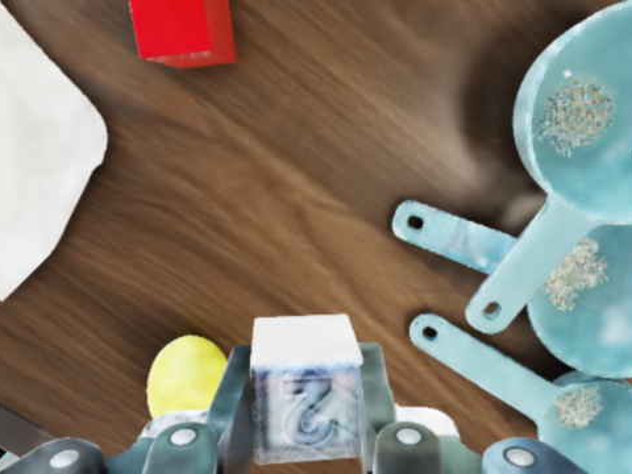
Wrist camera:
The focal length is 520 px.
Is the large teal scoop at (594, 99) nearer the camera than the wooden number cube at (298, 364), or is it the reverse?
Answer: wooden number cube
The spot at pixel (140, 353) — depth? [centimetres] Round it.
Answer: 31
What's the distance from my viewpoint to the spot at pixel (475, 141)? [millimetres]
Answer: 270
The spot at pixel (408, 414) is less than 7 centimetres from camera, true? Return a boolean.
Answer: False
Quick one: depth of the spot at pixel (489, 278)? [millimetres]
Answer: 237
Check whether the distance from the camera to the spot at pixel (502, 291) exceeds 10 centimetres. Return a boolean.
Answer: True
